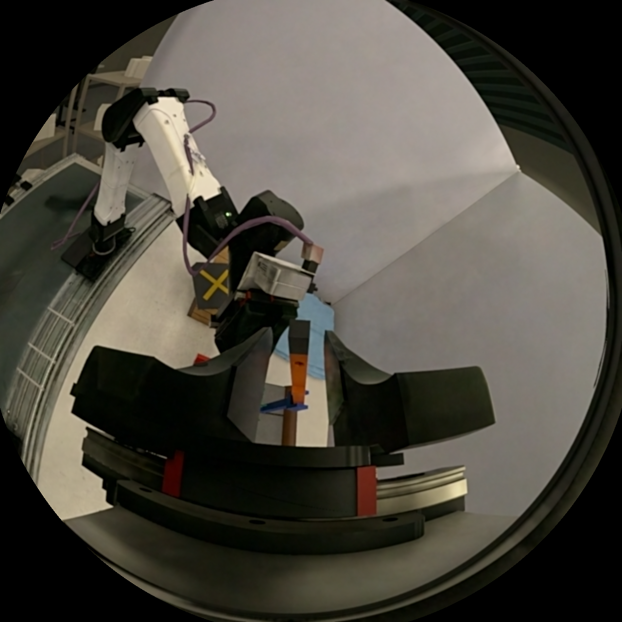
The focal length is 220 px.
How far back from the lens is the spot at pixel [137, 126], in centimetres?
16.4 centimetres.
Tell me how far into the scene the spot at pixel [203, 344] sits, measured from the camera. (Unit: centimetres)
51.6 centimetres.
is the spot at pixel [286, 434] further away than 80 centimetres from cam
No.
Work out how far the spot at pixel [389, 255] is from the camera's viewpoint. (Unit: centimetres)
78.6 centimetres.
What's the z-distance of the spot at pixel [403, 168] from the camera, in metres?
0.528 metres.
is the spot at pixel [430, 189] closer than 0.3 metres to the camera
No.
